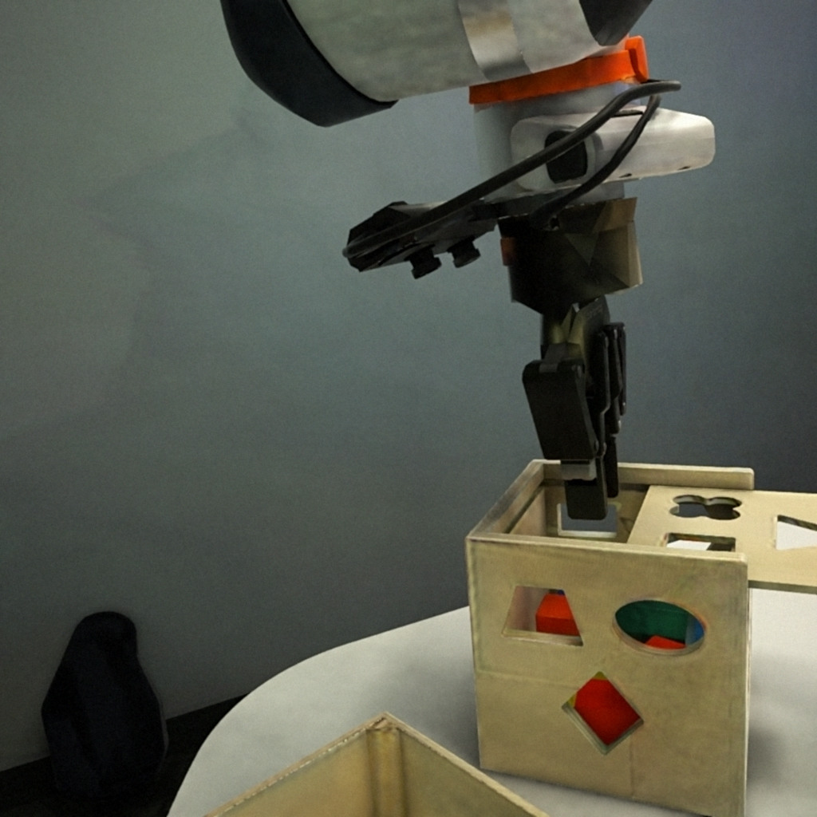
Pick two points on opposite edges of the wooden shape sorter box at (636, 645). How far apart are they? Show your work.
Physical size ≈ 19.4 cm
Edge pixels: (630, 799), (644, 464)
Size in the image = √((644 - 630)² + (799 - 464)²) = 335 px
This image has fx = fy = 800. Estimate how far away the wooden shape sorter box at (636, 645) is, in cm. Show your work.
Distance from the camera = focal length · physical size / size in the image = 800 · 19.4 / 335 = 46.3 cm
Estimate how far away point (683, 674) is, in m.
0.393
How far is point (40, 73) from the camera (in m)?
1.377
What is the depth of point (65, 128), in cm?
140.7
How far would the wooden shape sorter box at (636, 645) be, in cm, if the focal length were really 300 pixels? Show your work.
Distance from the camera = focal length · physical size / size in the image = 300 · 19.4 / 335 = 17.4 cm
